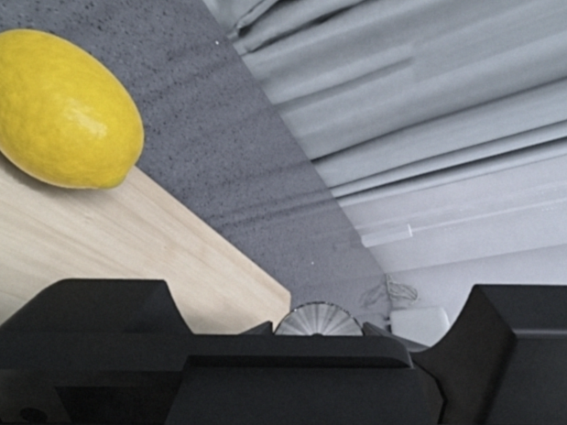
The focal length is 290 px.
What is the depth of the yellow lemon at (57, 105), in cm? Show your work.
Physical size ≈ 6.7 cm
Opposite edges: (17, 166), (91, 56)
Apparent size = √((91 - 17)² + (166 - 56)²) = 133 px
Distance = focal length × physical size / apparent size = 290 × 6.7 / 133 = 14.6 cm
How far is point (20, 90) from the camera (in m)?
0.135
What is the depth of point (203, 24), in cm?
42.1
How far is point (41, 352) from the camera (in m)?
0.037
